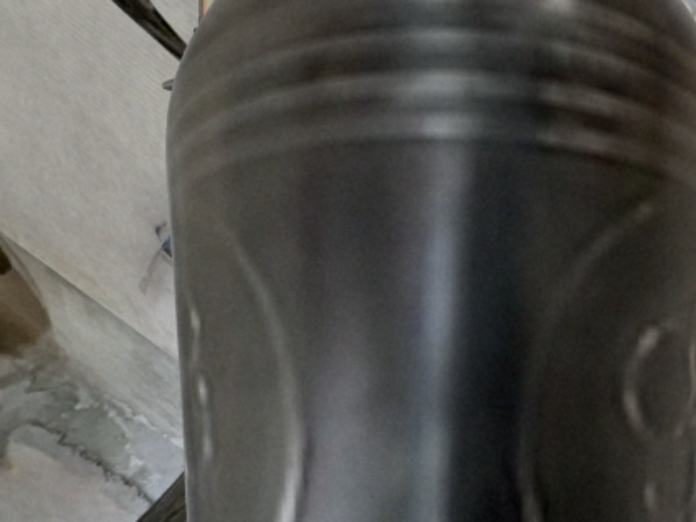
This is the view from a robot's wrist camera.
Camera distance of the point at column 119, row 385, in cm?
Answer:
131.5 cm
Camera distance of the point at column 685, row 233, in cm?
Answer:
3.8 cm
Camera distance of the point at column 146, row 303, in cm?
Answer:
93.0 cm
